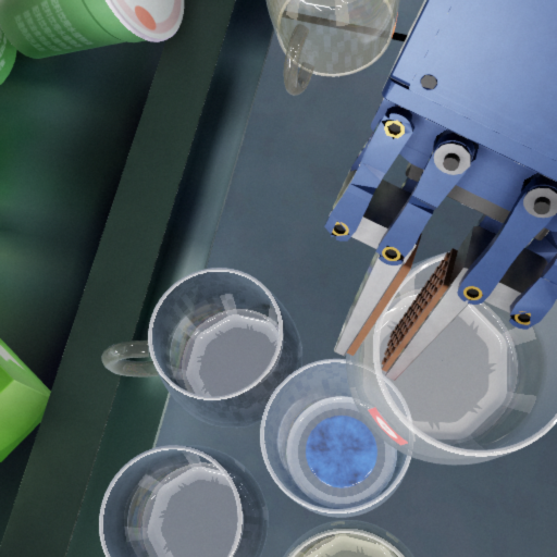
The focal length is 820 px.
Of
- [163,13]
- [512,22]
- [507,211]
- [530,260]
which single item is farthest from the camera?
[163,13]

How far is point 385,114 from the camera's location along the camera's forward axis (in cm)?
23.2

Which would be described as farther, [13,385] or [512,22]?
[13,385]

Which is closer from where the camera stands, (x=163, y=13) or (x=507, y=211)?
(x=507, y=211)

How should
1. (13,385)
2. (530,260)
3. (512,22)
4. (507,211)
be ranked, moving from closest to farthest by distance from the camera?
(512,22)
(507,211)
(530,260)
(13,385)

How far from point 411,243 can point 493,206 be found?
28mm

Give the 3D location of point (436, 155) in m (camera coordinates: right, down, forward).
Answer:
(0.045, -0.035, 0.233)

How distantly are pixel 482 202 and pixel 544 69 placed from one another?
0.171ft

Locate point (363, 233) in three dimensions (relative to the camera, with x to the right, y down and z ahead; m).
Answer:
(0.028, -0.015, 0.269)

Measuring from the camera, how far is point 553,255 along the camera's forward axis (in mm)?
278

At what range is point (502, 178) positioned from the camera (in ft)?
0.783

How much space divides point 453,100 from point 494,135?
1.5 centimetres

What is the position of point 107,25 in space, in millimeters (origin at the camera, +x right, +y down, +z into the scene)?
(-119, -175, 570)

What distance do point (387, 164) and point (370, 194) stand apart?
0.013 meters

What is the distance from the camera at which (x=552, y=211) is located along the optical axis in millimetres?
234

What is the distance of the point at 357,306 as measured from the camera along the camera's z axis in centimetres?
29.3

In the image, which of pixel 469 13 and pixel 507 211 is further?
pixel 507 211

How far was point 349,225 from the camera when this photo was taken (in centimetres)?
26.3

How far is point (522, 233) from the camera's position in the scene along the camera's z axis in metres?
0.243

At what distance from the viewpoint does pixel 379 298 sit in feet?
0.941

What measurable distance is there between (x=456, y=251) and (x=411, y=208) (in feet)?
0.145

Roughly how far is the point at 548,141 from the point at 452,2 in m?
0.045

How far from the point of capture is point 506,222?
244 millimetres
